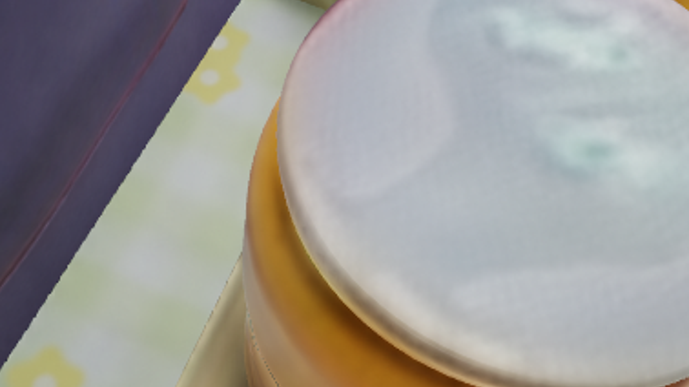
Looking at this photo, is pixel column 505, row 336 or pixel column 246, row 274 farther from where the picture was taken? -> Pixel column 246, row 274
Which is farther from the spot the photo was taken from, pixel column 314, row 165 or pixel column 168, row 376? -> Pixel column 168, row 376
what is distance of pixel column 427, row 192 to the camera
I need it in inches. -> About 3.1 inches
How distant is pixel column 427, row 192 from pixel column 505, row 336? I need it in inches. -> About 0.6 inches
Work out how far pixel column 617, row 353 is from the camera's viewpoint. I need it in inches. -> About 2.9 inches
Length of the straight line joining pixel column 288, row 322 and pixel column 617, row 353? I need it in inches. -> About 1.4 inches
depth of pixel column 288, row 322
I need it in inches. -> About 3.5 inches
what's the real distance pixel column 168, row 376 to pixel column 246, row 274
I need it in inches. -> About 7.8 inches
